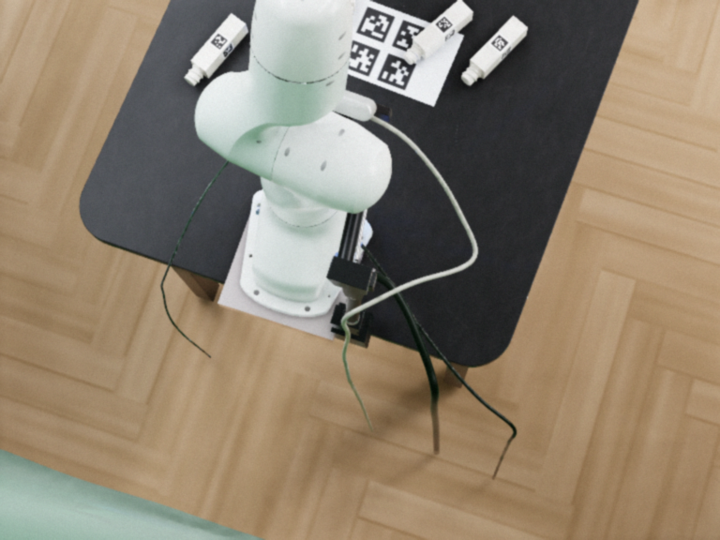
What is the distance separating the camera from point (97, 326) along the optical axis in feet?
8.35

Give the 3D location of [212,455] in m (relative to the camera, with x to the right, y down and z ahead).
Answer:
(-0.307, 0.385, 2.473)

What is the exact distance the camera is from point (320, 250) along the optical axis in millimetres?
1683

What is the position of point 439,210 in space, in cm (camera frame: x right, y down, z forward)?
(12.1, -9.1, 181.0)

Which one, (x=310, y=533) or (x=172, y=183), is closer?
(x=172, y=183)

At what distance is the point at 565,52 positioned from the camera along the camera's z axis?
185.9 cm

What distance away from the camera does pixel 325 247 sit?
5.530 ft

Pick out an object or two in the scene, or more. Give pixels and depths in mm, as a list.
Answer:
- white desk leg (211,60): 1847 mm

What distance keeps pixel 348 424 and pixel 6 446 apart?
72.0 cm

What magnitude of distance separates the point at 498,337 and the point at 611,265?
841mm

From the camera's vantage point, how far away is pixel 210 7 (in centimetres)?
189.9

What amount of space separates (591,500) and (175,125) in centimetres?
117.5

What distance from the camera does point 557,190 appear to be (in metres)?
1.81

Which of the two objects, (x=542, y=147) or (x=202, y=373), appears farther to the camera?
(x=202, y=373)

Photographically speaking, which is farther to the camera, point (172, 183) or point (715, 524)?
point (715, 524)

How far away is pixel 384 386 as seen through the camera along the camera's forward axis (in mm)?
2491

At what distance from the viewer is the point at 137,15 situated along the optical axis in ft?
8.86

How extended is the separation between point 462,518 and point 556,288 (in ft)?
1.71
